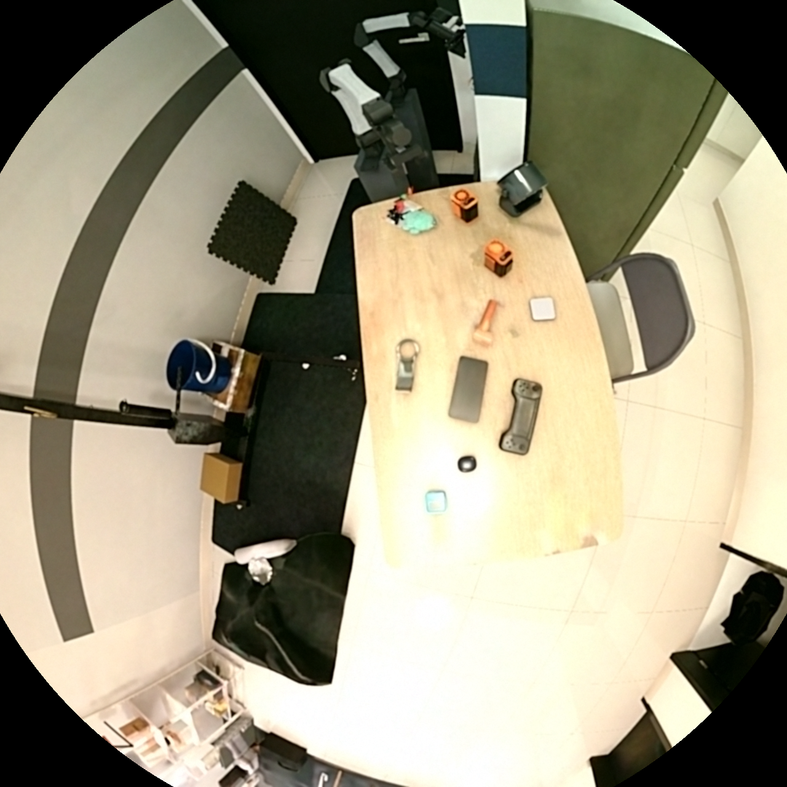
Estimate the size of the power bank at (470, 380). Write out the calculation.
Physical size ≈ 17.2 cm
Edges: (462, 420), (475, 357)
Size in the image = √((475 - 462)² + (420 - 357)²) = 64 px
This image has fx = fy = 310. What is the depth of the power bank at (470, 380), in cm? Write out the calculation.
Distance from the camera = focal length × physical size / size in the image = 310 × 17.2 / 64 = 83.3 cm
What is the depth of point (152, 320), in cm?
128.2
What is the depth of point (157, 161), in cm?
95.5
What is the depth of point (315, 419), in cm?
176.6
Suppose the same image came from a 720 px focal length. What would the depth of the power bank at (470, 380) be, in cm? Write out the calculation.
Distance from the camera = focal length × physical size / size in the image = 720 × 17.2 / 64 = 193.5 cm
